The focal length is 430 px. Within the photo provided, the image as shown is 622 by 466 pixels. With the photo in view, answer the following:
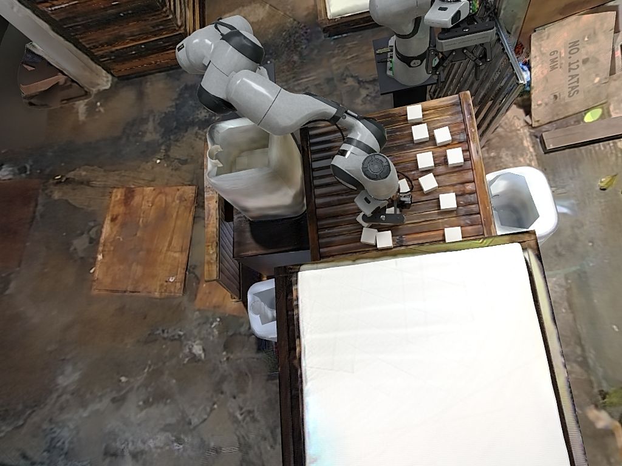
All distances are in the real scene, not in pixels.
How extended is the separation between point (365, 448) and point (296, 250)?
0.880 metres

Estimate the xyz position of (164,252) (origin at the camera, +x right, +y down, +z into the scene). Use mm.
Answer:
(-750, 101, 2212)

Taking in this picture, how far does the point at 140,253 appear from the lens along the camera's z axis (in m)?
2.243

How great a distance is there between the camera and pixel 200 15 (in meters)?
2.517

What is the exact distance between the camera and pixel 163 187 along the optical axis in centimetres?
232.0

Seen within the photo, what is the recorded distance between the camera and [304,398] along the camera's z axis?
906mm

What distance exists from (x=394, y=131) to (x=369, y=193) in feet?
1.313

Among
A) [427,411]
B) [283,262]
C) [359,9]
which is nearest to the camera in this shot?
[427,411]

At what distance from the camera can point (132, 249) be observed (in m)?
2.259

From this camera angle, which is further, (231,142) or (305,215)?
(305,215)

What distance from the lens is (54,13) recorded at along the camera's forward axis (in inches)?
80.84

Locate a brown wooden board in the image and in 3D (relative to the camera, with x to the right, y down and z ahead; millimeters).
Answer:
(134, 213), at (-949, -103, 2316)

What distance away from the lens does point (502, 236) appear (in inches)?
35.96

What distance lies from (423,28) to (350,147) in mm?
529

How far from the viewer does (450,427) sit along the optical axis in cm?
82.2

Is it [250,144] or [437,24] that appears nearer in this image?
[437,24]

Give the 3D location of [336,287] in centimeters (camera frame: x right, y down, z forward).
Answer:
(5.6, 12.1, 95.0)

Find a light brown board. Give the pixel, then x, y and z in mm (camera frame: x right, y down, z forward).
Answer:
(564,83), at (1059, -625, 1799)

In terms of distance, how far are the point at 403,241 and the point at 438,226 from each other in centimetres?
11.6
